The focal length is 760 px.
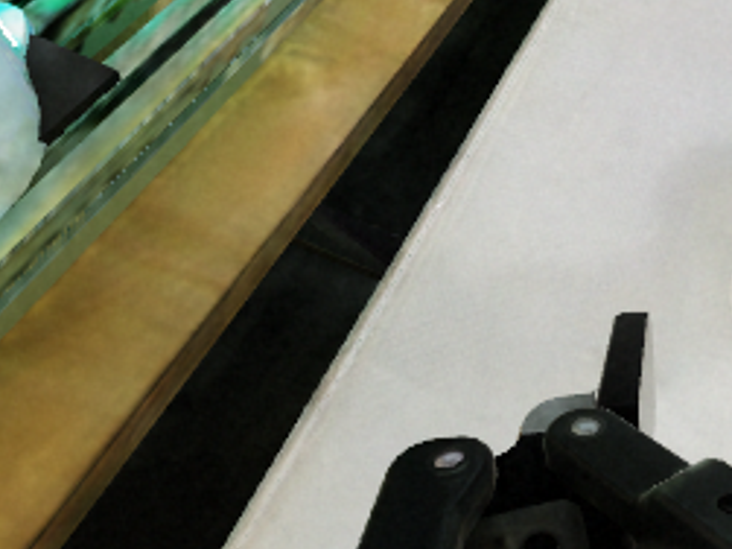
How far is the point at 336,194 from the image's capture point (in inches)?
54.44

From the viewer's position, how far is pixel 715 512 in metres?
0.079

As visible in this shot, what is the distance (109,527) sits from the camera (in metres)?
1.191

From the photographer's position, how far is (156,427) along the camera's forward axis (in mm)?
1241

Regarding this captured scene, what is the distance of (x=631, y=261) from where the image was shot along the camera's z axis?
0.837 feet

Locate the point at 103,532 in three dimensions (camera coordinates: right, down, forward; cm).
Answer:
(-27.7, 31.0, 118.9)

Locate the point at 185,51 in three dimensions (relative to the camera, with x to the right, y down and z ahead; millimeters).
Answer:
(-83, -119, 456)

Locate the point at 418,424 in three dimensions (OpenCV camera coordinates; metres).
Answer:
(0.019, 0.044, 0.241)

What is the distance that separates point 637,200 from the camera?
0.871 feet

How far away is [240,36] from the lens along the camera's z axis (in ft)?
1.529

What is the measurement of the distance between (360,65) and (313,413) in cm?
30.1

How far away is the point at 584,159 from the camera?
275 mm

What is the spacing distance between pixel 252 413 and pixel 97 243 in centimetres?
80.4

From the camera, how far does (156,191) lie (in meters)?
0.467
